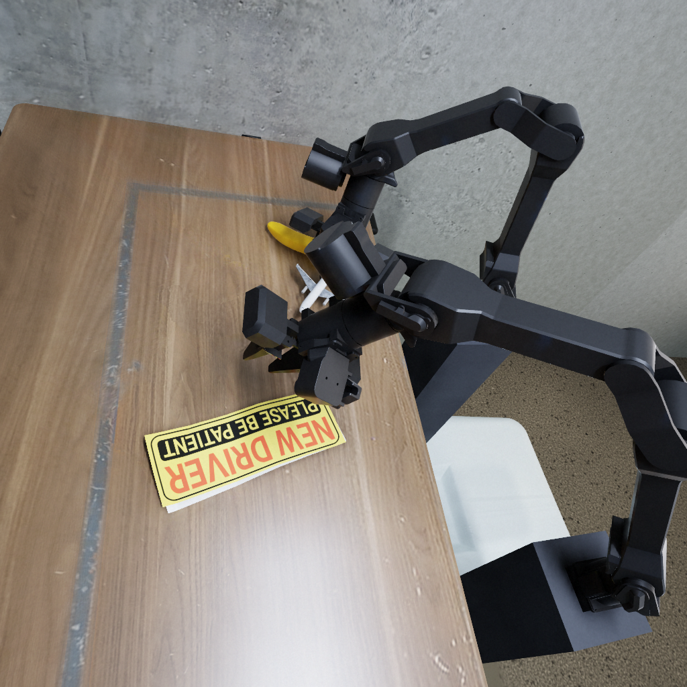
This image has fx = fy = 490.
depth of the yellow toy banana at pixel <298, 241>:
923 millimetres
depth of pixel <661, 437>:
419 millimetres
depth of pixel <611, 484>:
1888 millimetres
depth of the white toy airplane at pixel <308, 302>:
828 millimetres
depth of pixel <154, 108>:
1057 millimetres
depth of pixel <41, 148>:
934 millimetres
